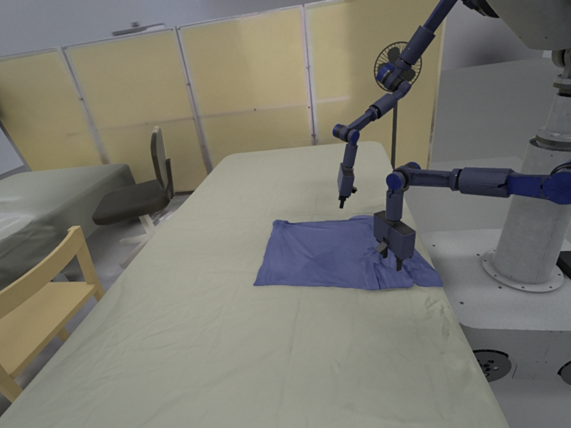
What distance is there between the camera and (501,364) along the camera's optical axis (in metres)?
1.00

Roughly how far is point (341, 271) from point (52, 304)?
1.17m

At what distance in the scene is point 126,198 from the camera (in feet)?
6.59

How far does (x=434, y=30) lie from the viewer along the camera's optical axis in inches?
42.84

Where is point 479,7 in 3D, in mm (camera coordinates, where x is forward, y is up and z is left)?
(875, 622, -586)

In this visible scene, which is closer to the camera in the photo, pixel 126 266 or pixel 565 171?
pixel 565 171

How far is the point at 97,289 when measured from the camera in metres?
1.29

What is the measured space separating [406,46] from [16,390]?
5.990ft

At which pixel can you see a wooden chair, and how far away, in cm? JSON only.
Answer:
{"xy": [14, 324], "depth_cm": 113.9}

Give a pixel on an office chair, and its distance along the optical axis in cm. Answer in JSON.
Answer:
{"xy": [134, 207], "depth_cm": 186.9}

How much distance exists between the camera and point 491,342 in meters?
0.95

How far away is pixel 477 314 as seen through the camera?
0.97m

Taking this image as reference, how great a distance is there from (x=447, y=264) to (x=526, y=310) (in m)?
0.29

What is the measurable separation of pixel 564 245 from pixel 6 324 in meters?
2.23

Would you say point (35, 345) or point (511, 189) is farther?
point (35, 345)

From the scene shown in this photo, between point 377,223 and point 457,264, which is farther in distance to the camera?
point 457,264

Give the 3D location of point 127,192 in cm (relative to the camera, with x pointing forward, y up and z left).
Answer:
(210.1, 14.9, 111.3)

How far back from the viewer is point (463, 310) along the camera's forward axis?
99.5 centimetres

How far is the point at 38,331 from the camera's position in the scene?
1091 mm
